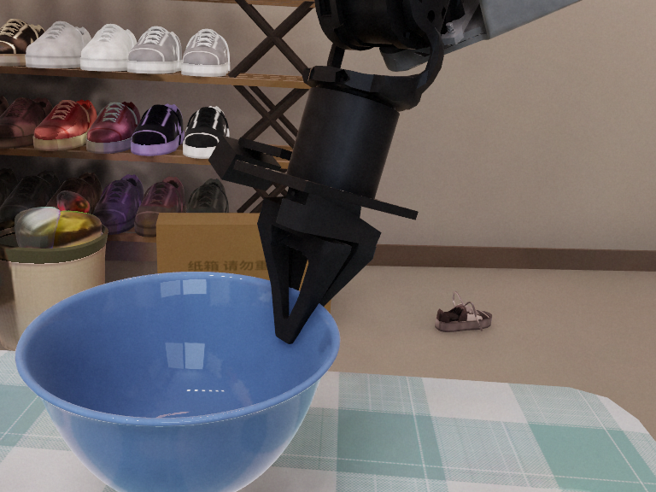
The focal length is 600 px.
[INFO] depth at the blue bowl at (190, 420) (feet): 0.8
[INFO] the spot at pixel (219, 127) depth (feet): 5.1
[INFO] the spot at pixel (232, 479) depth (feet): 1.0
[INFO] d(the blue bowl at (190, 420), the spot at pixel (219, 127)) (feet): 4.5
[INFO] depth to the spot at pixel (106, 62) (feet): 4.6
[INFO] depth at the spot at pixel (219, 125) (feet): 5.1
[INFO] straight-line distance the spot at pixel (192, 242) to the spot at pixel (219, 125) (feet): 1.1
